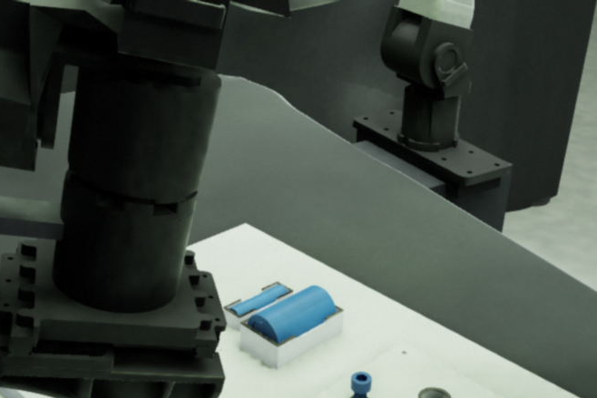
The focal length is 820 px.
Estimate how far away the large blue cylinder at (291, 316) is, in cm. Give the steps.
Real size ≈ 2.9 cm
Opposite edges: (283, 299), (301, 334)
Size in the image = √((301 - 283)² + (334 - 299)²) = 39 px
Depth = focal length × real size / size in the image = 820 × 2.9 / 39 = 61.0 cm
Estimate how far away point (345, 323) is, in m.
0.615
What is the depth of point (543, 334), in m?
0.627
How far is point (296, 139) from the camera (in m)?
0.954
